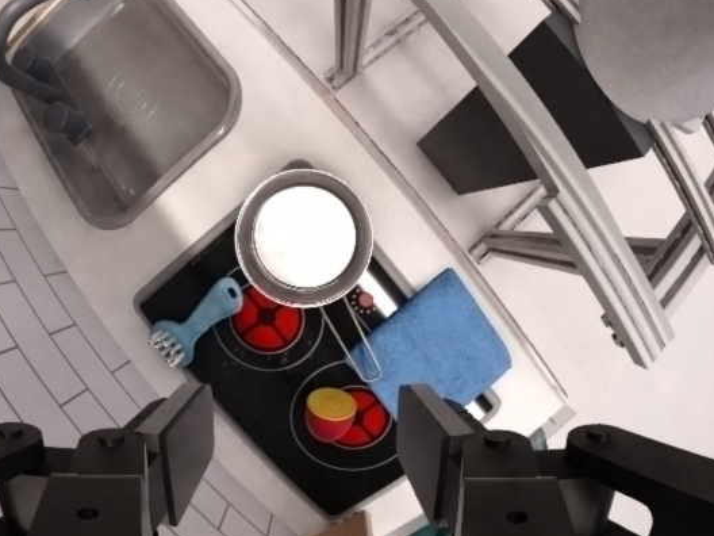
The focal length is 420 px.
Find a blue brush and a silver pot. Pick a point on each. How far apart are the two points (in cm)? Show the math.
Blue brush: pixel (171, 343), depth ≈ 31.6 cm
Silver pot: pixel (300, 222), depth ≈ 32.7 cm
Difference in the image plane ≈ 14.3 cm
Depth difference = 32.7 − 31.6 = 1.1 cm
Distance = √(difference in the image plane² + depth difference²) = √(14.3² + 1.1²) = 14.3 cm
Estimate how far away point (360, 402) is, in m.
0.322
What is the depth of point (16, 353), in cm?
22.6
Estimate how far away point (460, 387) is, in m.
0.311
